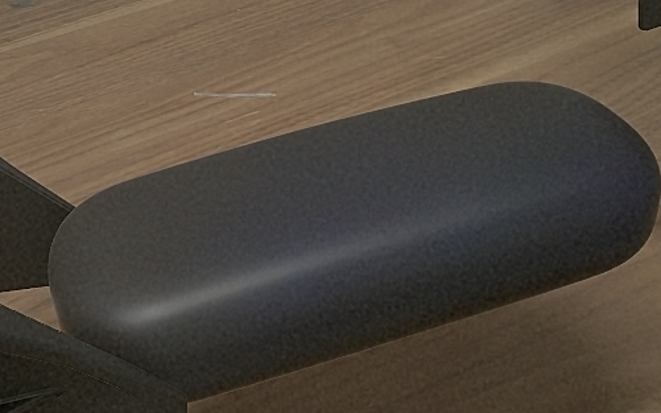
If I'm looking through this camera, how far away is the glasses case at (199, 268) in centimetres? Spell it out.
twenty-four centimetres
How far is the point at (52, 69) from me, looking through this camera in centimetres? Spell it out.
fifty-two centimetres
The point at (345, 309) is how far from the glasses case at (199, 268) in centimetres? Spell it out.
four centimetres
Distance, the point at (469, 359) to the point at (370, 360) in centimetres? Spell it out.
three centimetres
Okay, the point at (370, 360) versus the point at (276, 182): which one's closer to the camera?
the point at (276, 182)
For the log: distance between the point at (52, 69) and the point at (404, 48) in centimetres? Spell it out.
eighteen centimetres
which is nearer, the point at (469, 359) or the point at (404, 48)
the point at (469, 359)
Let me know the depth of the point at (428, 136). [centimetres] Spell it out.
twenty-eight centimetres
